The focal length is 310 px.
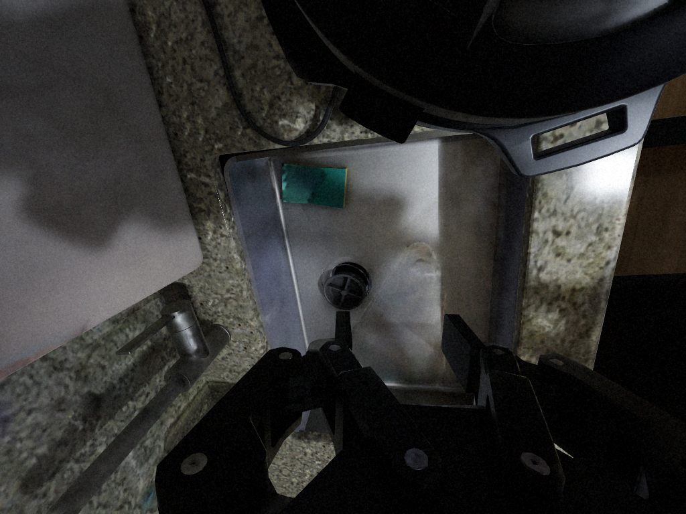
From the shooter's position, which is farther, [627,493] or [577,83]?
[577,83]

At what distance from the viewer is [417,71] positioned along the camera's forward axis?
0.406 ft

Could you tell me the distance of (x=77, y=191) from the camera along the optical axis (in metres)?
0.301

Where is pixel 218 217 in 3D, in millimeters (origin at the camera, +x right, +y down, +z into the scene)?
(-175, -55, 432)

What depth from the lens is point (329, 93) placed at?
344 mm

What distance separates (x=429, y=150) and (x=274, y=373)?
466 mm

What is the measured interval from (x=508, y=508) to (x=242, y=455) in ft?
0.193

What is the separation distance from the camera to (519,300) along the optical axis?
0.407 metres

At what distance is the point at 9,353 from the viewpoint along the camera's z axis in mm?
258

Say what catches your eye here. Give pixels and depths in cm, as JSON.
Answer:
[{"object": "green sponge", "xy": [322, 179], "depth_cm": 51.9}, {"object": "black sink stopper", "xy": [339, 289], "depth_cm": 59.8}, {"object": "black power cord", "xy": [248, 121], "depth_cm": 36.6}, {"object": "faucet", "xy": [199, 347], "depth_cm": 44.4}]

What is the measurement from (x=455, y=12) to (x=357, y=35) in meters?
0.040

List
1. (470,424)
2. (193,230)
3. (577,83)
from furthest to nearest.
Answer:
(193,230)
(577,83)
(470,424)

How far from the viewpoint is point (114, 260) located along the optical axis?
13.25 inches

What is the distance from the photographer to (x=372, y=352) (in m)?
0.664

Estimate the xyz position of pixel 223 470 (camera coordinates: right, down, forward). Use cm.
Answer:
(-2.6, 4.7, 6.7)

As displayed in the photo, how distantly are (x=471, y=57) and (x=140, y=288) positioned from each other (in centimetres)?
39.9

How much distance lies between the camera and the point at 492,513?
0.204 ft

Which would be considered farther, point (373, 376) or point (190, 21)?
point (190, 21)
